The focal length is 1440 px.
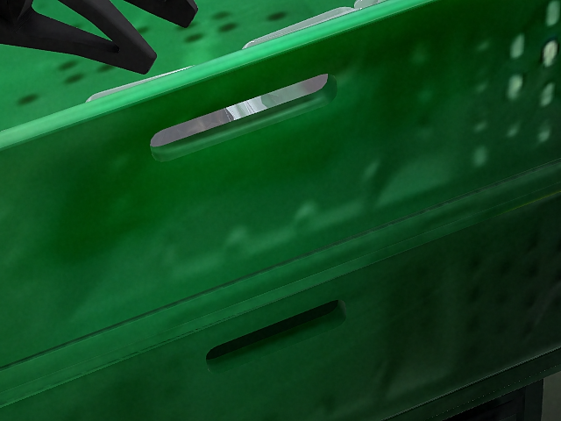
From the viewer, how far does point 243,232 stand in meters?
0.906

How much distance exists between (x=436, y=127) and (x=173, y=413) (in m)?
0.275

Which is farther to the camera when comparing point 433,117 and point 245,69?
point 433,117

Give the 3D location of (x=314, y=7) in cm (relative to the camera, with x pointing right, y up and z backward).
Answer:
(2.7, 16.1, -114.9)

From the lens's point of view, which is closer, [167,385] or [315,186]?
[315,186]

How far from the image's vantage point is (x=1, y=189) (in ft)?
2.638

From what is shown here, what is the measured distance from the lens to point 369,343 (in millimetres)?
1039

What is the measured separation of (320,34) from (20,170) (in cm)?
18.6

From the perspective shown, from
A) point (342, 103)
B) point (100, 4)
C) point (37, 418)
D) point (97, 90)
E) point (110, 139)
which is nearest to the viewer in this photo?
point (100, 4)

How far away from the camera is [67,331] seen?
2.967 feet

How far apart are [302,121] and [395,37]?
74mm

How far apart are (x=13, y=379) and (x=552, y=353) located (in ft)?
1.473

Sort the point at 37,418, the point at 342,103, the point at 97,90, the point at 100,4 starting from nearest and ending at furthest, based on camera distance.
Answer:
the point at 100,4 < the point at 342,103 < the point at 37,418 < the point at 97,90

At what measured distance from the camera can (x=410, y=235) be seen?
0.972 metres

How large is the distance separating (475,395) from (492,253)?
0.163 meters

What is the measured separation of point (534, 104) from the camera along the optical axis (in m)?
0.932

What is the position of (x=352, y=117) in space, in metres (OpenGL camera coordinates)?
(0.044, 0.057, -0.874)

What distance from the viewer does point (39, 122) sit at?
79.5 cm

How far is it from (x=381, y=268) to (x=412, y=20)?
0.692 ft

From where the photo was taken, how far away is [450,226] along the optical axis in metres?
0.984

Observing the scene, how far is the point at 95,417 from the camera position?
3.185 ft

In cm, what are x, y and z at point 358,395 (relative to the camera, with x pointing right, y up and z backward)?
(5.9, -13.8, -107.8)

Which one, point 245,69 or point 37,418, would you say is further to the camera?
point 37,418
